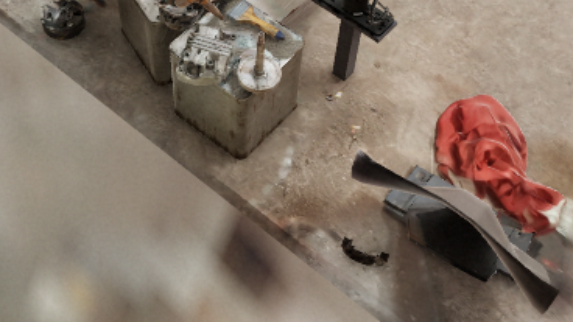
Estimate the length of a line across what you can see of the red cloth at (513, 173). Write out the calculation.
Actual size ≈ 37.5 cm
Edge pixels: (439, 117), (560, 208)
Apparent size = √((560 − 439)² + (208 − 117)²) = 151 px
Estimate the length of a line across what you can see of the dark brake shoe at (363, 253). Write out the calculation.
Actual size ≈ 10.7 cm
Edge pixels: (341, 245), (384, 262)
Apparent size = √((384 − 341)² + (262 − 245)²) = 46 px
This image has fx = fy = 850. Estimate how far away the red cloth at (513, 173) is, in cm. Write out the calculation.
Distance = focal length × actual size ÷ apparent size = 850 × 37.5 ÷ 151 = 211.1 cm
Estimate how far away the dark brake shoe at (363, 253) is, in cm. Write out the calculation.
Distance = focal length × actual size ÷ apparent size = 850 × 10.7 ÷ 46 = 197.7 cm
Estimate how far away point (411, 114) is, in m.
2.248
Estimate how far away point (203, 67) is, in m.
1.911
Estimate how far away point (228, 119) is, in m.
2.024
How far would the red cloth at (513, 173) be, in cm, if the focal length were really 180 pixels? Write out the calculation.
Distance = focal length × actual size ÷ apparent size = 180 × 37.5 ÷ 151 = 44.7 cm
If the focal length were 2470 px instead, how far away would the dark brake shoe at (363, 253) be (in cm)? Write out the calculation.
Distance = focal length × actual size ÷ apparent size = 2470 × 10.7 ÷ 46 = 574.5 cm
